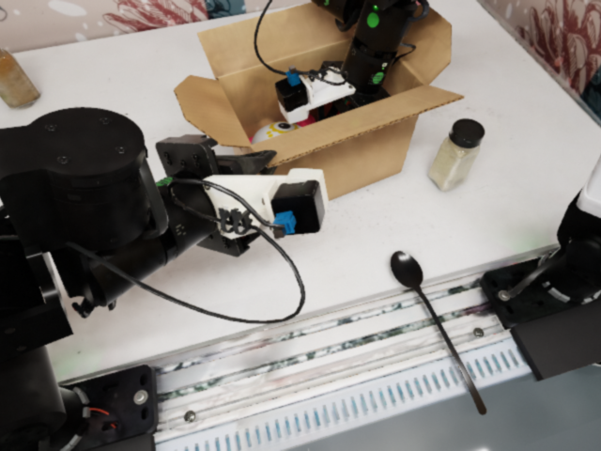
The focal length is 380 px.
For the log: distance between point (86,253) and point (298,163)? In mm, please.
299
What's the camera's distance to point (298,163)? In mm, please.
468
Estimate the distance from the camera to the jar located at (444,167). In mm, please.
543
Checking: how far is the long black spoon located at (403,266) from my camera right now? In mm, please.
508
